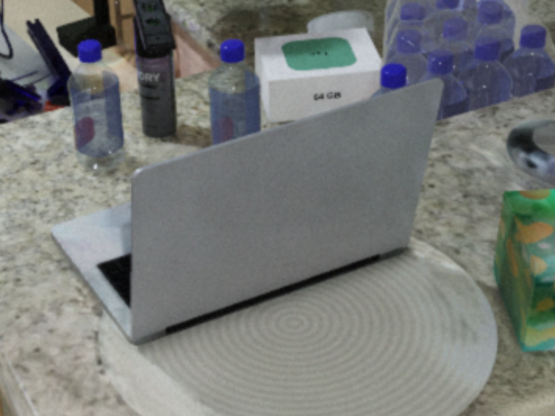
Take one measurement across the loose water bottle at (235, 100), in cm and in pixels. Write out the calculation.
Physical size ≈ 6.3 cm
Edge pixels: (209, 102), (259, 100)
Apparent size = sqrt((259 - 209)^2 + (102 - 100)^2) = 50 px
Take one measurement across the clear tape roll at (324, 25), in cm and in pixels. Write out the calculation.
Physical size ≈ 9.0 cm
Edge pixels: (312, 19), (373, 25)
Apparent size = sqrt((373 - 312)^2 + (25 - 19)^2) = 61 px
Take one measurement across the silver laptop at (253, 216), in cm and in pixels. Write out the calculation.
Physical size ≈ 36.7 cm
Edge pixels: (79, 277), (428, 156)
Apparent size = sqrt((428 - 79)^2 + (277 - 156)^2) = 369 px
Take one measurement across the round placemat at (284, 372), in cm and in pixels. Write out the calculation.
Physical size ≈ 35.7 cm
Edge pixels: (131, 409), (495, 322)
Apparent size = sqrt((495 - 131)^2 + (409 - 322)^2) = 374 px
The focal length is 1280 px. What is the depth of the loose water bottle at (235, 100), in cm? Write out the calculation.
Distance = focal length * physical size / apparent size = 1280 * 6.3 / 50 = 161.3 cm
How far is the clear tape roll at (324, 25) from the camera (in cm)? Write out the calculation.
Distance = focal length * physical size / apparent size = 1280 * 9.0 / 61 = 188.9 cm
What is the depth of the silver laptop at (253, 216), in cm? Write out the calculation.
Distance = focal length * physical size / apparent size = 1280 * 36.7 / 369 = 127.3 cm
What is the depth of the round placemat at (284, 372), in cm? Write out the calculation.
Distance = focal length * physical size / apparent size = 1280 * 35.7 / 374 = 122.2 cm
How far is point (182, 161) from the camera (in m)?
1.08
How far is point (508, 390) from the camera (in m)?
1.13
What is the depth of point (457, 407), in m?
1.12
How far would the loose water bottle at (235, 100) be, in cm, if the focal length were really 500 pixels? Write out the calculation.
Distance = focal length * physical size / apparent size = 500 * 6.3 / 50 = 63.0 cm
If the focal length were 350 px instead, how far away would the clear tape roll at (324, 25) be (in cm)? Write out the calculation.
Distance = focal length * physical size / apparent size = 350 * 9.0 / 61 = 51.6 cm
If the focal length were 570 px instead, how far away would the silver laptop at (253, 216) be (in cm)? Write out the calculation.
Distance = focal length * physical size / apparent size = 570 * 36.7 / 369 = 56.7 cm
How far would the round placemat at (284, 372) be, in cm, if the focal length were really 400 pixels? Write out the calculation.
Distance = focal length * physical size / apparent size = 400 * 35.7 / 374 = 38.2 cm
